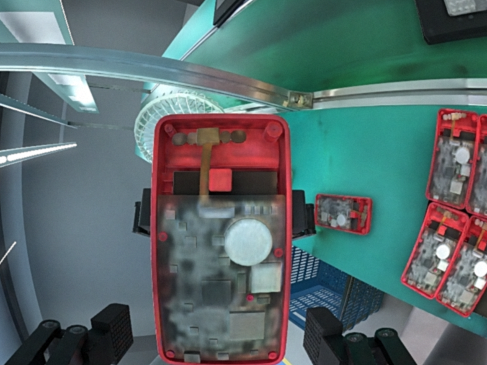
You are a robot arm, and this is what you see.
gripper has to go left to reach the aluminium post at (99, 65)? (Y/N) Y
offset fingertips→the surface at (391, 98), gripper frame, all three axes
Report lengths in cm. Positive means right and up and forward. 26.8, 21.4, 22.7
which direction should the robot hand go, and how much, to face the surface at (258, 203) straight on
Report lengths in cm. Positive means right and up. 1.8, 5.0
